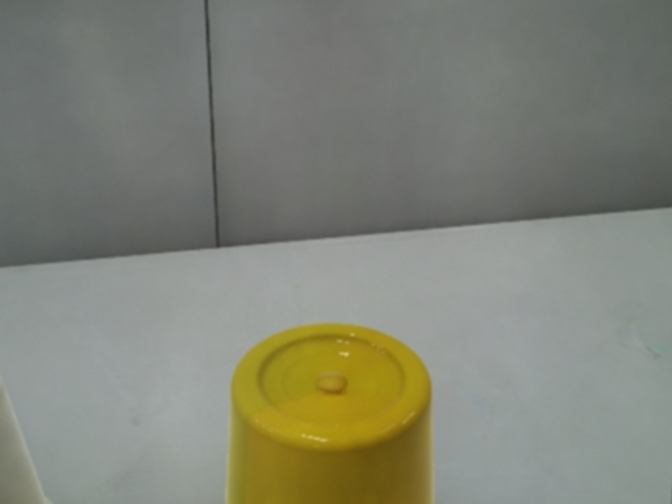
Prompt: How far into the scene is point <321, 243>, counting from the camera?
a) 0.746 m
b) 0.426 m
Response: b

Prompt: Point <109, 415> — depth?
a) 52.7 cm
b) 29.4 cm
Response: b

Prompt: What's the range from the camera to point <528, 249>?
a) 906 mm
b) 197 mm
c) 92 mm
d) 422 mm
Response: d

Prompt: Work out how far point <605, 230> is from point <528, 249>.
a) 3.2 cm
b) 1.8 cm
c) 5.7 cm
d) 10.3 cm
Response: c

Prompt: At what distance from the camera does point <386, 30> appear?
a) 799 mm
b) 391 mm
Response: b

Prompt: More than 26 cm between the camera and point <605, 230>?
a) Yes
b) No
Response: a

